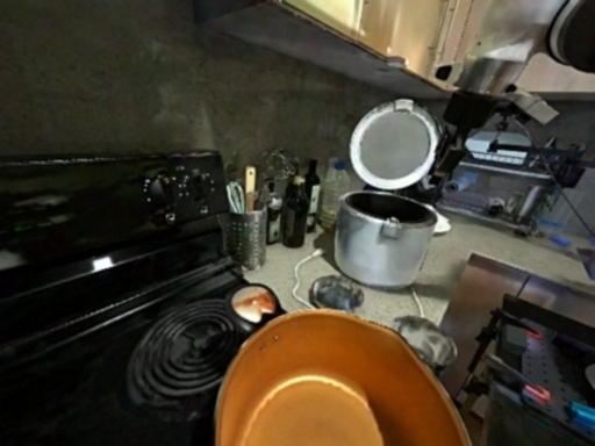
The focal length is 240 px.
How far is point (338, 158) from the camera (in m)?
1.105
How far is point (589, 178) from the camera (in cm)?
107.6
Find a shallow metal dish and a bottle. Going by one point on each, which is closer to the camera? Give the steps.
Shallow metal dish: pixel (330, 288), depth ≈ 64.7 cm
Bottle: pixel (293, 217), depth ≈ 77.3 cm
Comparison: 64.7 < 77.3
Closer: shallow metal dish
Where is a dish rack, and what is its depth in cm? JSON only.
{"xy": [509, 223], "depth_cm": 114.9}
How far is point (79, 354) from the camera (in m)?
0.394
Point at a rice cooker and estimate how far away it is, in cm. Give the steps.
Position in the image: (393, 251)
Edges: (335, 227), (426, 252)
Span in the image = √((426 - 335)² + (252 - 227)²) = 94 px
Physical span ≈ 24.8 cm
Depth = focal length · physical span / span in the image = 240 · 24.8 / 94 = 63.3 cm
